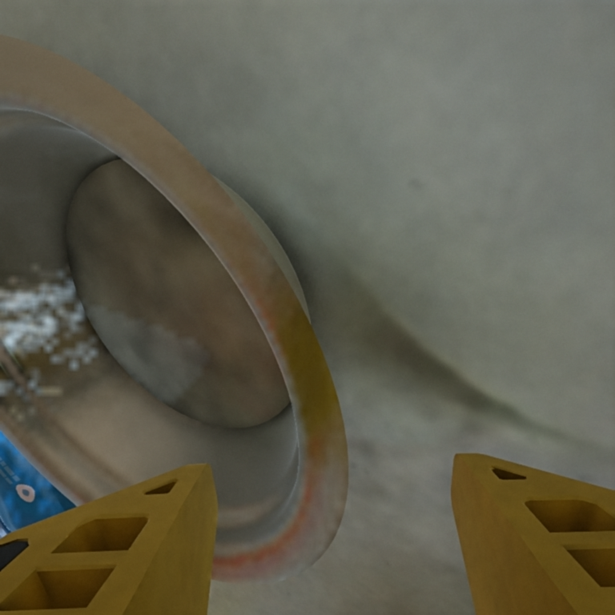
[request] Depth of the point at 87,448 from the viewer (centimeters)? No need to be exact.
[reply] 16 centimeters
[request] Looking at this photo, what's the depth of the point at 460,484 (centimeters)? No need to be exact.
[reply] 9 centimeters
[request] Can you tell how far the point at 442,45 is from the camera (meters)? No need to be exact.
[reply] 0.08 meters
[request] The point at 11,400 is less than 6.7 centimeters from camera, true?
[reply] No
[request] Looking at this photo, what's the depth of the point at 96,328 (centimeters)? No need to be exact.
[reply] 16 centimeters
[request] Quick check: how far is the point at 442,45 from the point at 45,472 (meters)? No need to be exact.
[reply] 0.17 meters
